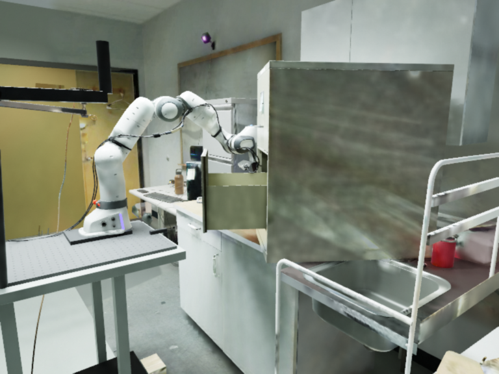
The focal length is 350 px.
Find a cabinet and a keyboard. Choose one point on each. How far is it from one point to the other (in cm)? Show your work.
Cabinet: at (381, 153), depth ~ 134.8 cm
Keyboard: at (162, 198), depth ~ 322.3 cm
Offset across the image ~ 133.1 cm
Depth offset = 322.3 - 134.8 = 187.5 cm
Total distance = sqrt(offset across the image**2 + depth offset**2) = sqrt(133.1**2 + 187.5**2) = 229.9 cm
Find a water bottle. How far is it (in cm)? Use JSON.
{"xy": [179, 182], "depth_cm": 340.2}
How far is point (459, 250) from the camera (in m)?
1.44
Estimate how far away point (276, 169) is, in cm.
132.3
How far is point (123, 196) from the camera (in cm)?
157.4
